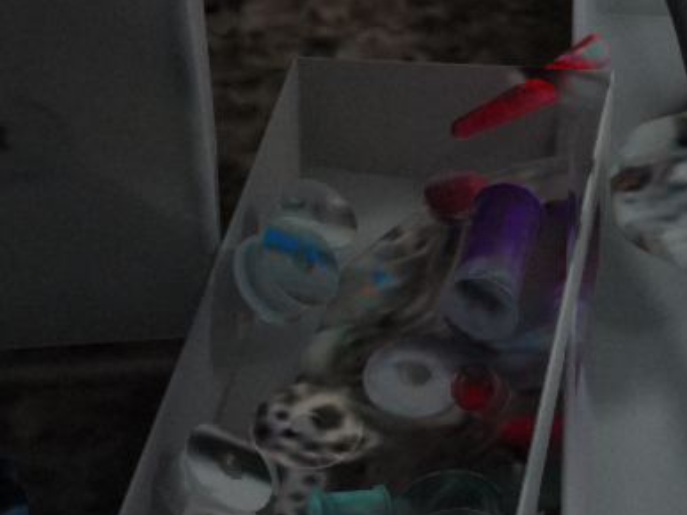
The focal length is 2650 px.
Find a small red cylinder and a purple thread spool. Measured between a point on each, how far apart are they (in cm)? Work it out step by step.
Small red cylinder: pixel (478, 388), depth ≈ 49.6 cm
Purple thread spool: pixel (515, 219), depth ≈ 53.2 cm
Difference across the image ≈ 3.4 cm
Depth difference = 53.2 − 49.6 = 3.6 cm
Total distance = √(difference across the image² + depth difference²) = √(3.4² + 3.6²) = 5.0 cm
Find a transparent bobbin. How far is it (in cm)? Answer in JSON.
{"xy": [432, 514], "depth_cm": 47.2}
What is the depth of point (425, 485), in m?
0.48
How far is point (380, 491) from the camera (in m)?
0.49
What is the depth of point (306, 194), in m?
0.54
